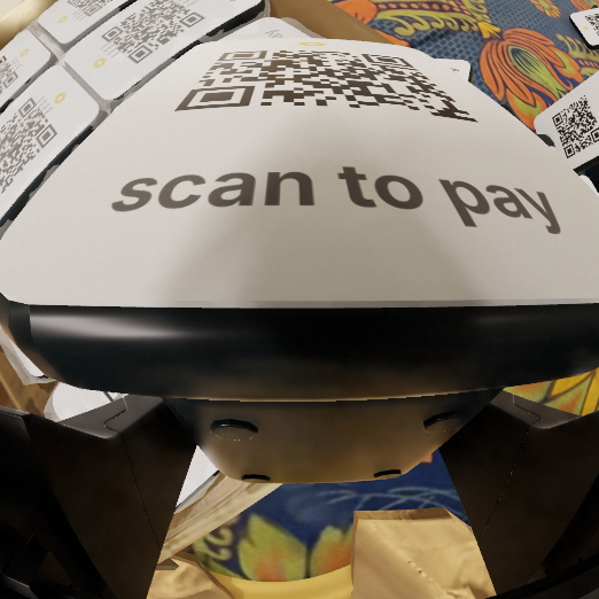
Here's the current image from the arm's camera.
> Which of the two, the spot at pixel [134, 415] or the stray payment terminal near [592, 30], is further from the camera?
stray payment terminal near [592, 30]
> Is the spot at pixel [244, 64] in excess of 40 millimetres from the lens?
Yes.
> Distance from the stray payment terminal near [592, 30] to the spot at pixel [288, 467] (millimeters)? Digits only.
897
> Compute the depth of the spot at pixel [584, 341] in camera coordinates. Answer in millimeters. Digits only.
34
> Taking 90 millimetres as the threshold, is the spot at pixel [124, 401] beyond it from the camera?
No.
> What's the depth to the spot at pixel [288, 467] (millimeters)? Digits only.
75
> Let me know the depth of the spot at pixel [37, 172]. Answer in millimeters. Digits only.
183
